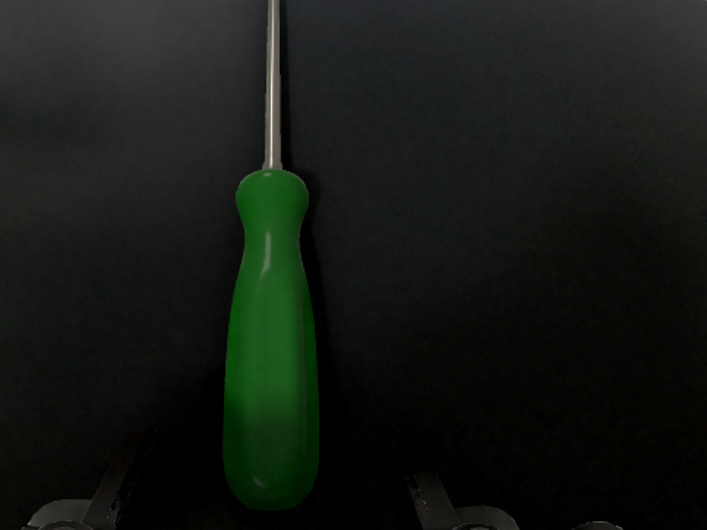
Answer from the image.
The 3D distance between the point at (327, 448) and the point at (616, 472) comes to 4 inches.
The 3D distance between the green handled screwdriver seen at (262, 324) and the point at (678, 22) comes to 14 inches.
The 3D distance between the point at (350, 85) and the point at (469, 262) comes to 4 inches.
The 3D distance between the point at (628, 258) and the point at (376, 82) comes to 5 inches.
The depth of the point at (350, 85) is 9 inches.
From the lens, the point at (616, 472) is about 6 inches away.
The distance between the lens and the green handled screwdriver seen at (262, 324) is 6 inches.
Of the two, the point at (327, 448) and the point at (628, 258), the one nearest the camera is the point at (327, 448).
